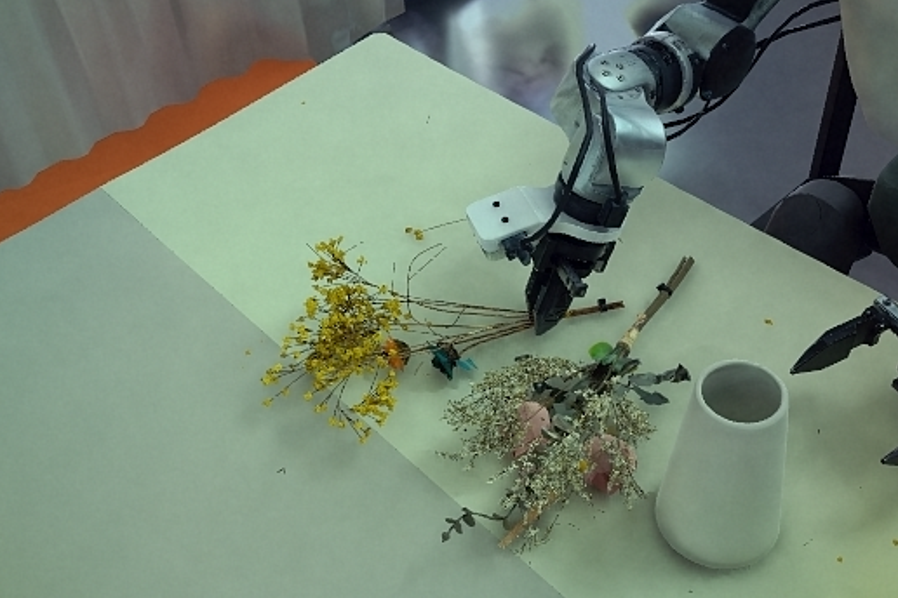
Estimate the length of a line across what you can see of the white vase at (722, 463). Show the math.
Physical span: about 7.2 cm
Edges: (668, 459), (784, 469)
Span in pixels = sqrt((784 - 668)^2 + (469 - 459)^2) = 116 px
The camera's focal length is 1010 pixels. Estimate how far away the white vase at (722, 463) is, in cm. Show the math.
Distance = focal length * physical span / span in pixels = 1010 * 7.2 / 116 = 62.7 cm
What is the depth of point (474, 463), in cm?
76.3
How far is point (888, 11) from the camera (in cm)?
80.3
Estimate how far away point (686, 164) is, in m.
2.194
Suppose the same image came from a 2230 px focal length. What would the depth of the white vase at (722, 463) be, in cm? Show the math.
Distance = focal length * physical span / span in pixels = 2230 * 7.2 / 116 = 138.4 cm
